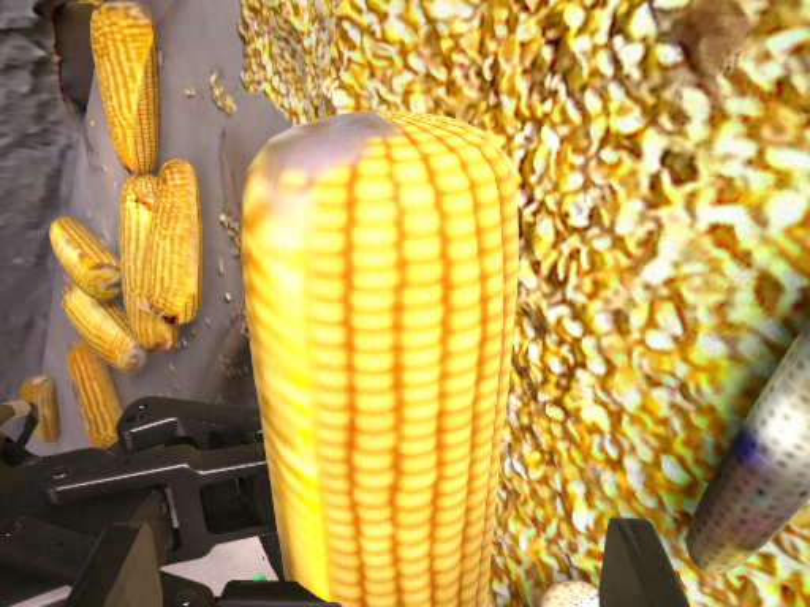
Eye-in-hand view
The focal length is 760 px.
Input: What is the current distance between the fingertips and the corn ear at x=337, y=250 (millimeters)?
Output: Close to 51 mm.
Input: What is the two-direction offset between the gripper axis and pixel x=439, y=201 (millimeters)?
Output: Needs 10 mm to the right and 56 mm up to point at pixel x=439, y=201.
Input: Determine the axial distance between the fingertips and pixel x=582, y=484. In millimeters, please.
Output: About 170 mm along the axis.
Input: How far off is pixel x=527, y=356 from whoever took this picture (millimeters)?
Output: Pixel x=527, y=356 sits about 348 mm away.
Input: Looking at this frame, should the TCP go left to align with pixel x=582, y=484? True or false?
Output: false
Input: Which side would I find pixel x=527, y=356 on relative to my fingers, left or right?
Output: Right, that's it.
